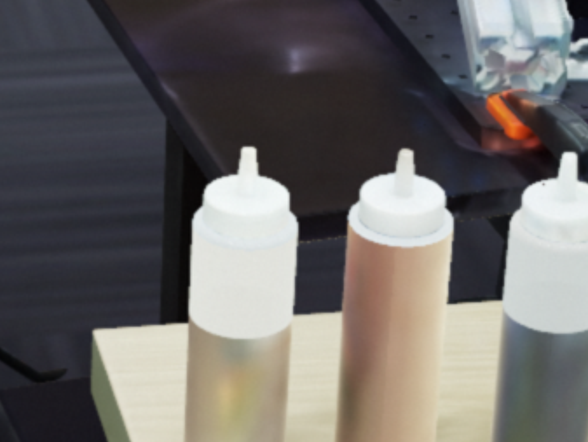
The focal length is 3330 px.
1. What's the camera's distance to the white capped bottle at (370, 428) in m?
1.55
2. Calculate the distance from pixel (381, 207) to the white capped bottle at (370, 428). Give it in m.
0.11
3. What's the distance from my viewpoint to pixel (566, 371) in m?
1.54
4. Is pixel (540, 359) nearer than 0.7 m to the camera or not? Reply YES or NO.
NO.
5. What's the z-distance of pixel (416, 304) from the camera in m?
1.52
